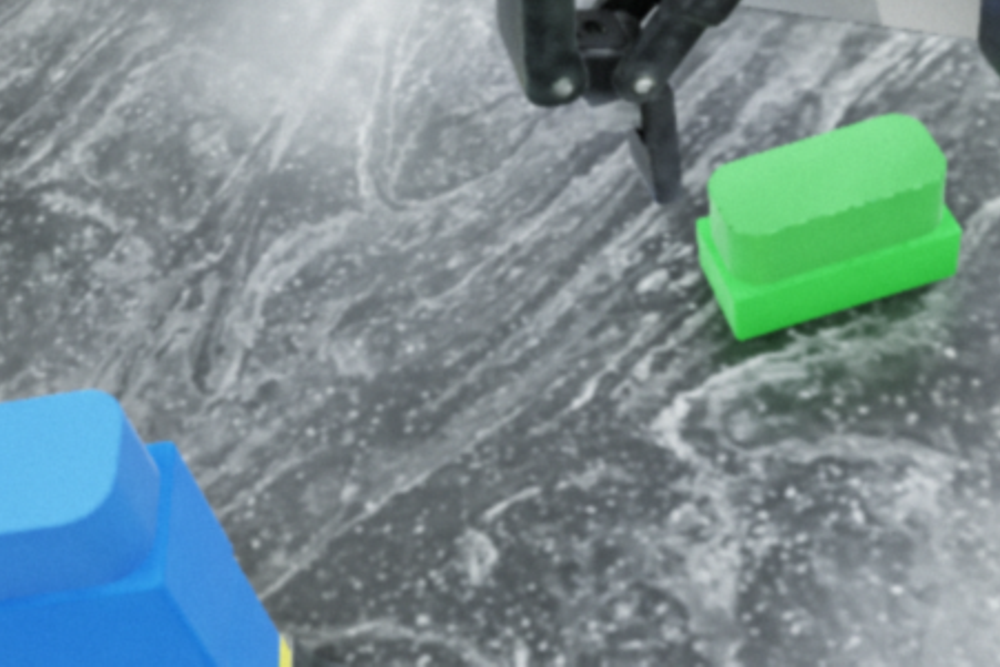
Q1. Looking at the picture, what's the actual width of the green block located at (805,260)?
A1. around 0.048 meters

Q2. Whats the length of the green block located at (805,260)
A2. around 0.067 meters

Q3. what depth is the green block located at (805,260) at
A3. around 0.394 meters

